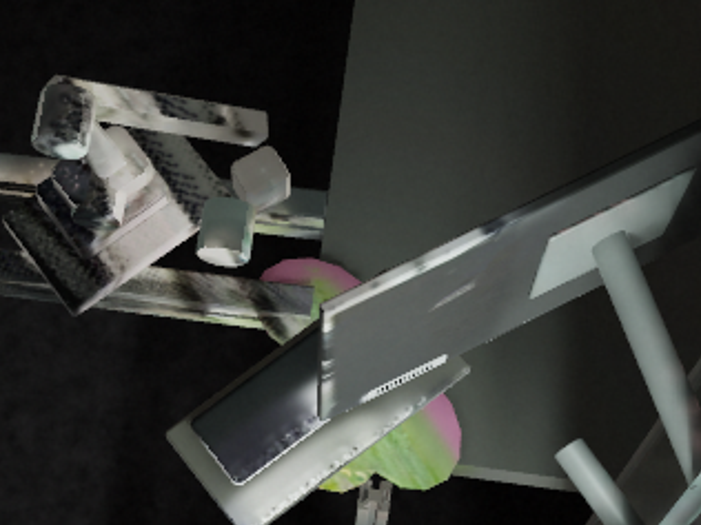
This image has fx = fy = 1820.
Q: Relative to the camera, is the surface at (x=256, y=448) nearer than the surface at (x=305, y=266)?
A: Yes.
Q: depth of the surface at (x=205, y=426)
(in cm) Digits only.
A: 134
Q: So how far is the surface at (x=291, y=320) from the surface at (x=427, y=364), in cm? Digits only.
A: 52
